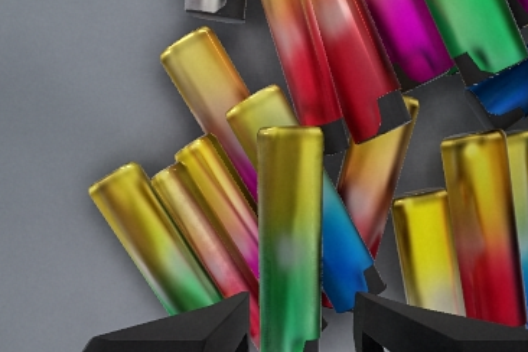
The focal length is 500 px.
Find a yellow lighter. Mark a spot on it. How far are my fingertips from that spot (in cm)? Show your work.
Where the fingertips would meet: at (302, 311), depth ≈ 15.2 cm
Yellow lighter: at (419, 224), depth ≈ 17.9 cm
Ahead = object depth - fingertip depth = 17.9 - 15.2 = 2.7 cm
Right of the fingertips ≈ 4.4 cm
Down from the fingertips ≈ -2.7 cm
Straight-line distance = sqrt(ahead^2 + right^2 + down^2) = sqrt(2.7^2 + 4.4^2 + (-2.7)^2) = 5.8 cm
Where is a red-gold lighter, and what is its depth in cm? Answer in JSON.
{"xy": [485, 269], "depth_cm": 17.6}
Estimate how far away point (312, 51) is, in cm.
15.3
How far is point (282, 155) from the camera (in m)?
0.153
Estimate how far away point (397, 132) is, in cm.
17.2
